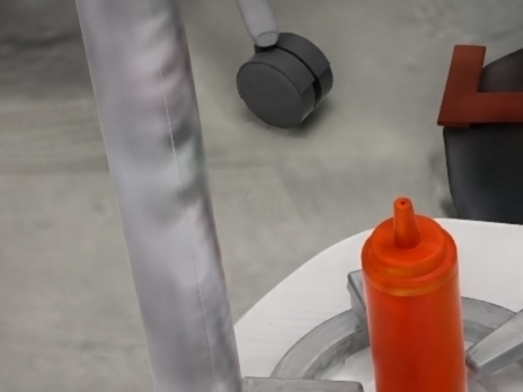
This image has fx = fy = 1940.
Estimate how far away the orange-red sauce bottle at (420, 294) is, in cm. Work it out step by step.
True span ≈ 3.5 cm
Endpoints: (365, 299), (459, 292)
Span in the image = sqrt((459 - 365)^2 + (299 - 292)^2) = 94 px
Depth = focal length * true span / span in the image = 1940 * 3.5 / 94 = 72.2 cm
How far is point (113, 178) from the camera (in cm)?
50.2
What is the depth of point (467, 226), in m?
0.862
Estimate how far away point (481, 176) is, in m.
1.461
